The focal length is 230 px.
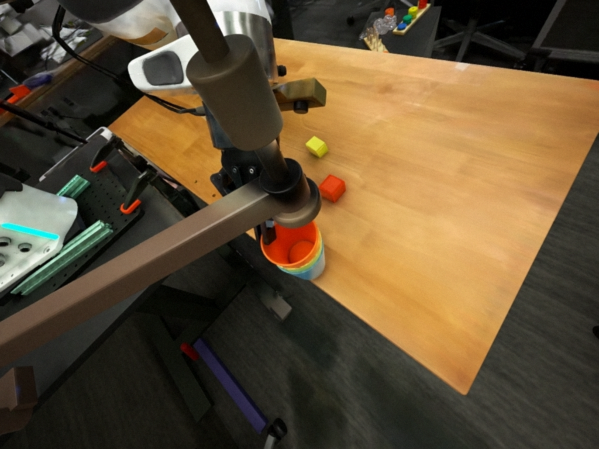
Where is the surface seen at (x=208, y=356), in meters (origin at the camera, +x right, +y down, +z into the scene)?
(-0.424, 0.617, 1.073)

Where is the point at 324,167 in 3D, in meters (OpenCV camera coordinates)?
(0.054, -0.122, 0.492)

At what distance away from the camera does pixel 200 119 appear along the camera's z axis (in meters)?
0.70

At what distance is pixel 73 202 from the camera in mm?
508

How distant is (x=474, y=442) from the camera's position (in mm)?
766

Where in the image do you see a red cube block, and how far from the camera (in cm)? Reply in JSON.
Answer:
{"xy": [335, 189], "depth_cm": 42.6}

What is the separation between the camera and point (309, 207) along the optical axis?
186mm

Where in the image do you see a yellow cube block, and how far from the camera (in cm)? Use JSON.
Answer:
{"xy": [316, 148], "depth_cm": 48.5}

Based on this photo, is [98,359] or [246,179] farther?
[98,359]

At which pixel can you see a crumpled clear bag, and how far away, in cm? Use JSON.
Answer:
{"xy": [379, 26], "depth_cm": 104.2}

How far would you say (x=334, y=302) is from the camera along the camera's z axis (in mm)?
1078

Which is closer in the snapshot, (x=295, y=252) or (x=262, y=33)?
(x=262, y=33)

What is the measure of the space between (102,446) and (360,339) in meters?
1.29

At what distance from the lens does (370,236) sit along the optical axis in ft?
1.31

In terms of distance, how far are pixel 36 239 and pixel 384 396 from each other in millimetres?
1128

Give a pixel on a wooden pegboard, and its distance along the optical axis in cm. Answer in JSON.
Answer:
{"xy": [374, 44], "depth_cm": 99.7}

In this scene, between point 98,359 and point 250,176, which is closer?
point 250,176

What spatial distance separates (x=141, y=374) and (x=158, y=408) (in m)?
0.20

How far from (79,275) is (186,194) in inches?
27.79

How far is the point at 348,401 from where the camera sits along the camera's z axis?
0.90 meters

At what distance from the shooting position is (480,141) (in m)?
0.42
